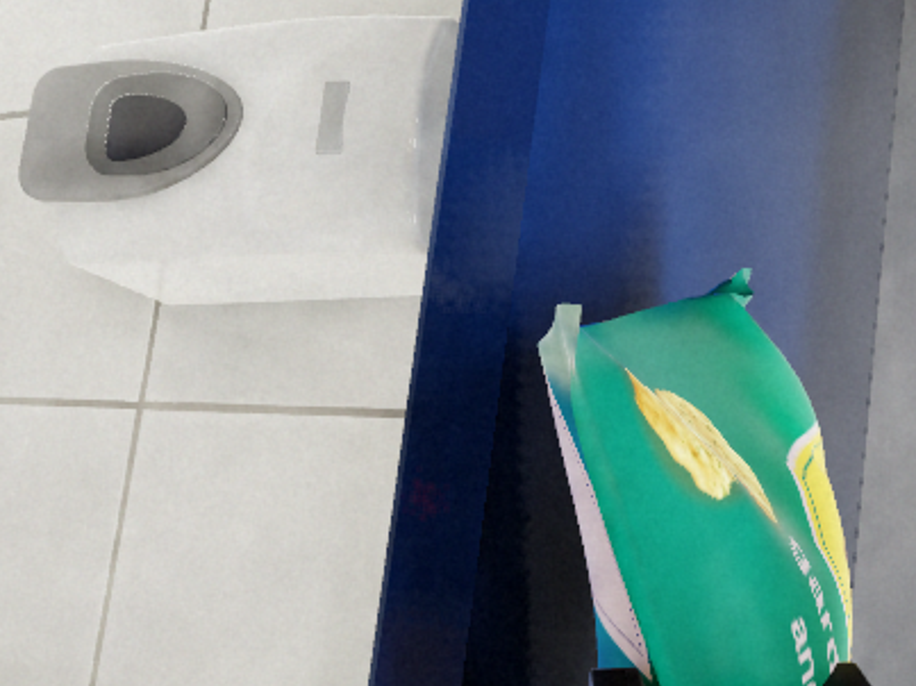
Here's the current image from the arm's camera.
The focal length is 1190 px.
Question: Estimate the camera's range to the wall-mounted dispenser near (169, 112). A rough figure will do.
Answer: About 61 centimetres.

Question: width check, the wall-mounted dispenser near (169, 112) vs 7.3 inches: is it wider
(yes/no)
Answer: No.

